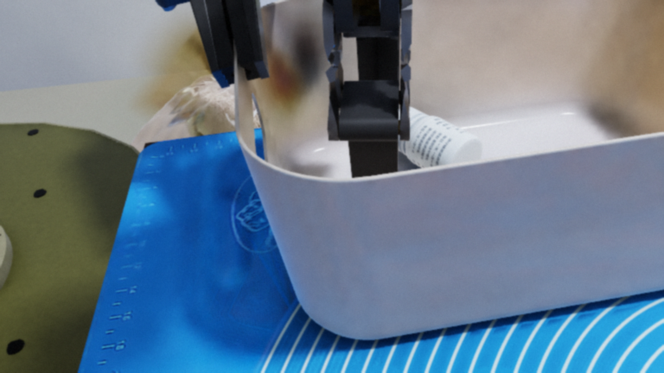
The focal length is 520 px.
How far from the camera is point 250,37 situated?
268 mm

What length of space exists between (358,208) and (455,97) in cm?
22.8

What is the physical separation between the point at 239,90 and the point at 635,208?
0.597 feet

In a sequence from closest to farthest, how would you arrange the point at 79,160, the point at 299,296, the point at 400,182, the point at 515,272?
the point at 400,182, the point at 515,272, the point at 299,296, the point at 79,160

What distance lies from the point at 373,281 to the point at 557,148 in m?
0.092

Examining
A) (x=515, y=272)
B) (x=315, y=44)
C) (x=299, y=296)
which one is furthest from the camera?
(x=315, y=44)

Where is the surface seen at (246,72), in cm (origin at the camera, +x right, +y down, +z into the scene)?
(-4.6, -6.2, 28.3)

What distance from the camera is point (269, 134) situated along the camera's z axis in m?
0.339

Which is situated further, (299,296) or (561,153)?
(299,296)

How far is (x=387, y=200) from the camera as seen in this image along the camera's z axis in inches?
7.63

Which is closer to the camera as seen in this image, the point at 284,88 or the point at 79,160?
the point at 284,88

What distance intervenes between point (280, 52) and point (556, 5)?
19.5 cm

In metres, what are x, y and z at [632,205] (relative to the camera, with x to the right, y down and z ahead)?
(0.126, 0.008, 0.219)

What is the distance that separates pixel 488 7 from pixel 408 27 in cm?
19.5

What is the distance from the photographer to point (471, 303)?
0.250 meters

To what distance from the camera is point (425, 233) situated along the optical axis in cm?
21.0

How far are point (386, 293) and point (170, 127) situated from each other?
0.878 metres

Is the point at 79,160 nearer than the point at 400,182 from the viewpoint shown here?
No

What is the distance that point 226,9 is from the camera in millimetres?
292

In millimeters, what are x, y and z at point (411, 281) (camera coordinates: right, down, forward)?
(35, 42, 230)

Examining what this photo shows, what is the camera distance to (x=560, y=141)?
385 millimetres

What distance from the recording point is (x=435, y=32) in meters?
0.362

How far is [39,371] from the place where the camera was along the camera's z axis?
359mm
